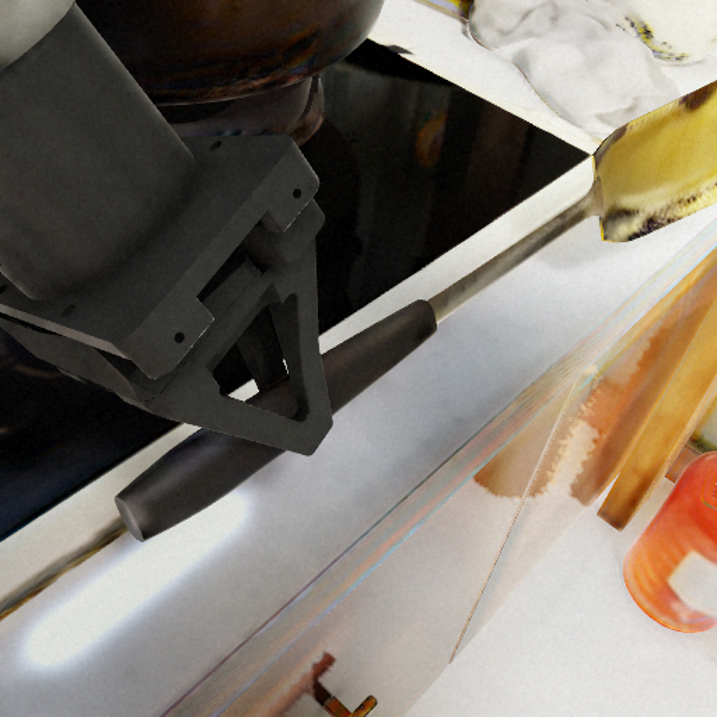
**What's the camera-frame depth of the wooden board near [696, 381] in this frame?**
The camera is 1008 mm from the wooden board near [696, 381].

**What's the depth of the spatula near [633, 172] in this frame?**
The camera is 394 mm from the spatula near [633, 172].

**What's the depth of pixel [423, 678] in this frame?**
The camera is 885 mm from pixel [423, 678].

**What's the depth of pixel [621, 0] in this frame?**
The camera is 600 mm from pixel [621, 0].

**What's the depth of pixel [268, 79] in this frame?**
The camera is 392 mm from pixel [268, 79].

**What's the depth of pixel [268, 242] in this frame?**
The camera is 201 mm from pixel [268, 242].

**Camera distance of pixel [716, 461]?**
It's about 1027 mm away.

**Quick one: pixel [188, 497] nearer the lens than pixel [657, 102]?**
Yes.

